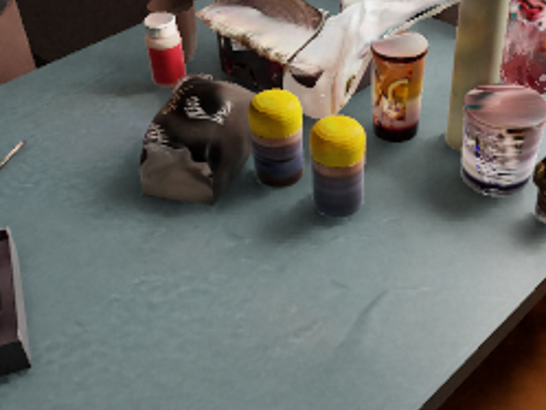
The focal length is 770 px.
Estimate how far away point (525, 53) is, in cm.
103.2
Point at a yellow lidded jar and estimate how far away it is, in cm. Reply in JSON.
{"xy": [281, 172], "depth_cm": 91.0}
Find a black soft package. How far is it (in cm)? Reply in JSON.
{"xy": [194, 165], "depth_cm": 87.4}
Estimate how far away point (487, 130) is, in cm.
85.8
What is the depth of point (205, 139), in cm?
87.7
